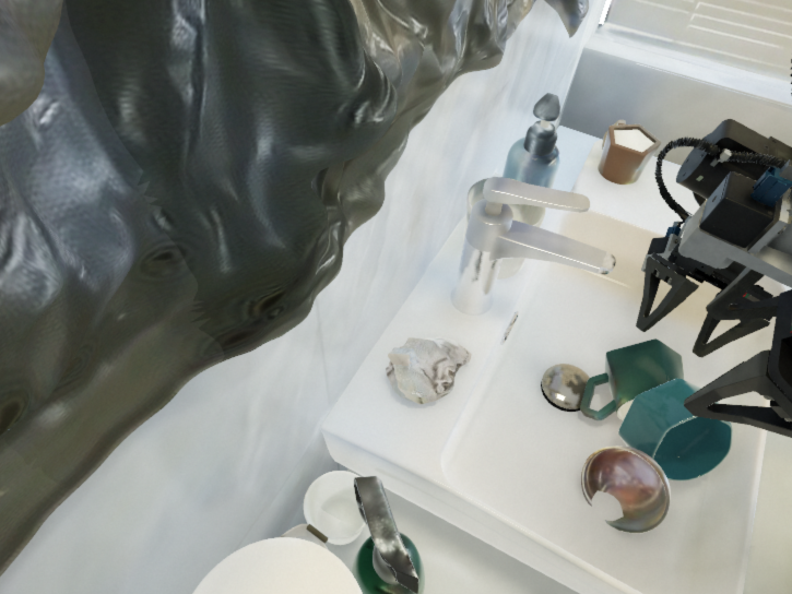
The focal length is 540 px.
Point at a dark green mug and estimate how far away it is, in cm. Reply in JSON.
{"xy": [630, 363], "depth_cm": 64.8}
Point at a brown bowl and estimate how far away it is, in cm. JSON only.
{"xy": [636, 484], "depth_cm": 60.9}
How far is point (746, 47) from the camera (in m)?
1.004
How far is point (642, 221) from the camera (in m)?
0.940
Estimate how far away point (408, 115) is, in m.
0.380
